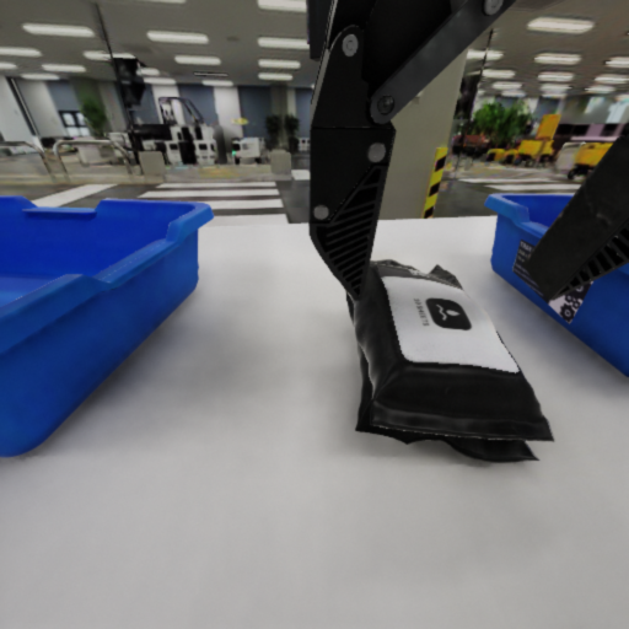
The z-distance from the camera to the black packet at pixel [440, 342] is 125 millimeters.
The camera depth at point [474, 429] is 113 millimeters.
Checking point [229, 608] against point [437, 479], the one with less depth is point [229, 608].
Looking through the camera, point [321, 5] is about 1161 millimeters away.
The estimated distance from point [437, 479] to the black packet at pixel [440, 342] is 64 millimeters.
Relative to the camera, point [316, 237] sits at a depth of 103 millimeters.
By my estimate, point [370, 521] is 115 millimeters from the camera.
